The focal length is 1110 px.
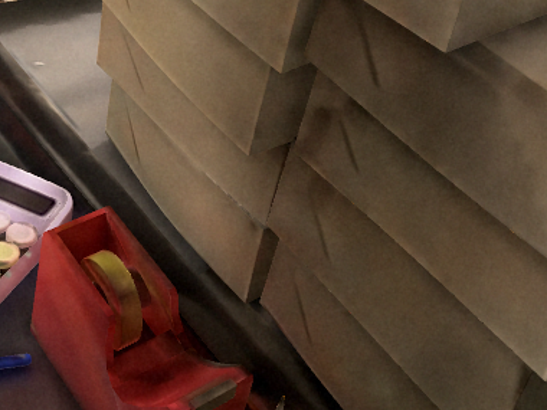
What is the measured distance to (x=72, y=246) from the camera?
624 mm

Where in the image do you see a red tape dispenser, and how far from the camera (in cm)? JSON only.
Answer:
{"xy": [182, 403], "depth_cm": 54.4}

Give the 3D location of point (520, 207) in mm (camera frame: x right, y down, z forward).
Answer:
(99, 1, 450)

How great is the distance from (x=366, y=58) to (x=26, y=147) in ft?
1.109

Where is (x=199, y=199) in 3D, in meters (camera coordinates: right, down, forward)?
(-0.044, -0.003, 0.660)

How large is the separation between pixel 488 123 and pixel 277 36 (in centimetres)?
11.4

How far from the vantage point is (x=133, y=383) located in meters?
0.580

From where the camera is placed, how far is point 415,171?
0.510 metres

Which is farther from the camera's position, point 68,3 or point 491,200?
point 68,3

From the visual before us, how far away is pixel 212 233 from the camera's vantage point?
0.659 meters

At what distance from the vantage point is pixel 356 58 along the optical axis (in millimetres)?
493

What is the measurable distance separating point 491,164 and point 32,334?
1.044 ft

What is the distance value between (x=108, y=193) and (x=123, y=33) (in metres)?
0.106

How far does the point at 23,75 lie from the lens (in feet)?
2.583

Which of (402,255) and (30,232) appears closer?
(402,255)

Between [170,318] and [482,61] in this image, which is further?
[170,318]

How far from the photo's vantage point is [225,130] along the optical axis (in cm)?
57.5

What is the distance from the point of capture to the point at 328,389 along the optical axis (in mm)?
612
